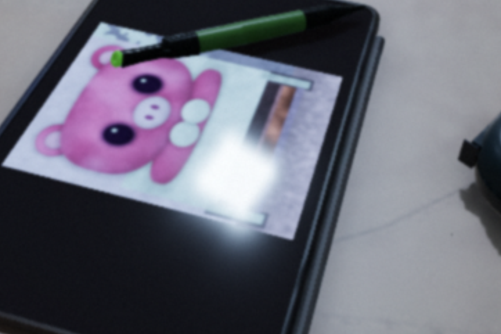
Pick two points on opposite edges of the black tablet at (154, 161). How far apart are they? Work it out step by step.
Real size ~ 17.1 cm
Edge pixels: (5, 118), (338, 214)
Size in pixels = sqrt((338 - 5)**2 + (214 - 118)**2) = 347 px
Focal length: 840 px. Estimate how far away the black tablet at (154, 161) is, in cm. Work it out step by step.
Distance from the camera = focal length * real size / size in pixels = 840 * 17.1 / 347 = 41.4 cm
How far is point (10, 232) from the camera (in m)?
0.367
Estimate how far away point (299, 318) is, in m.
0.350
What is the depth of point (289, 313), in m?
0.347
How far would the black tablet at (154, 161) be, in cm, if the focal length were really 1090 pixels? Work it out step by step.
Distance from the camera = focal length * real size / size in pixels = 1090 * 17.1 / 347 = 53.7 cm
